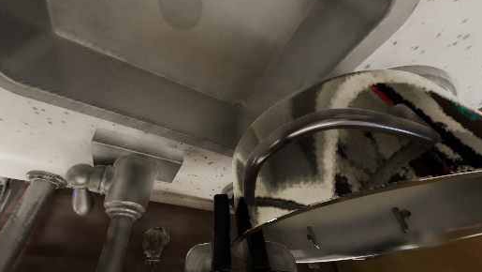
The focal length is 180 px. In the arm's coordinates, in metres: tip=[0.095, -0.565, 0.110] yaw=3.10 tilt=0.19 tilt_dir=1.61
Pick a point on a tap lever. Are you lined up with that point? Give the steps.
Tap lever: at (80, 177)
Where the gripper would land: (224, 62)
Offset right in the image ≈ -0.134 m
Offset up in the image ≈ -0.047 m
Image right, in the arm's axes = (cos(yaw), sin(yaw)) = (cos(3.10), sin(3.10)) = (-0.999, 0.042)
Image up, in the arm's axes = (-sin(yaw), cos(yaw)) = (-0.042, -0.999)
Move = offset right · image right + offset up · image up = -0.134 · (-0.999, 0.042) + (-0.047) · (-0.042, -0.999) = (0.136, 0.041) m
Goal = tip + move = (0.095, -0.565) + (0.136, 0.041) = (0.231, -0.524) m
Length of the move = √(0.136² + 0.041²) = 0.142 m
Lined up (within 0.02 m)? 0.142 ≥ 0.02, so no
